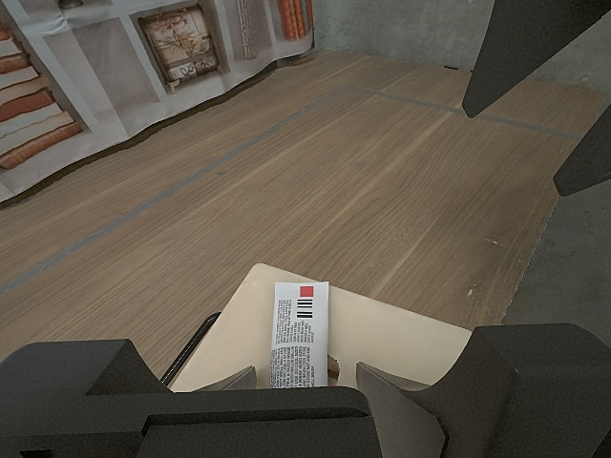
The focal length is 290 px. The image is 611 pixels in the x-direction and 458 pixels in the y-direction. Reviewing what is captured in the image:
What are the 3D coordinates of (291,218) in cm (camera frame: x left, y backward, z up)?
(1.9, -40.7, 1.5)

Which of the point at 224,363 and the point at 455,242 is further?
the point at 455,242

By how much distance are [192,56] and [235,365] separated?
66.3 centimetres

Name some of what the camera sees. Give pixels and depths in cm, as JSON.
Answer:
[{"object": "wooden drawer", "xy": [197, 336], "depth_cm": 24.7}, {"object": "white tube", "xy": [296, 348], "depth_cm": 15.0}]

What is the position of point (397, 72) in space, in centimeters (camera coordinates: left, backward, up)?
(-24.0, -75.6, 40.6)

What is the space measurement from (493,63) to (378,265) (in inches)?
8.93

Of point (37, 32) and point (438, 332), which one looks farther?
point (37, 32)

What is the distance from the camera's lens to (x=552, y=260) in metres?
0.851

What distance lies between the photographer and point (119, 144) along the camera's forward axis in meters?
0.602

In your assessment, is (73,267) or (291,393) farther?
(73,267)

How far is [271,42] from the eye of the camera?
0.782 m

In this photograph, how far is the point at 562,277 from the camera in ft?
2.810

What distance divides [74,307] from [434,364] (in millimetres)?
377

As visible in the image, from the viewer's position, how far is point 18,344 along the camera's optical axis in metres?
0.306

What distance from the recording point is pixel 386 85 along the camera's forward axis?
70.5 centimetres

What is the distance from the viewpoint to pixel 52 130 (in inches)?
19.44

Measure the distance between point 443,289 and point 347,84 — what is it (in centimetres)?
60.0

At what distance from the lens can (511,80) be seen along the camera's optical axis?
0.161 m
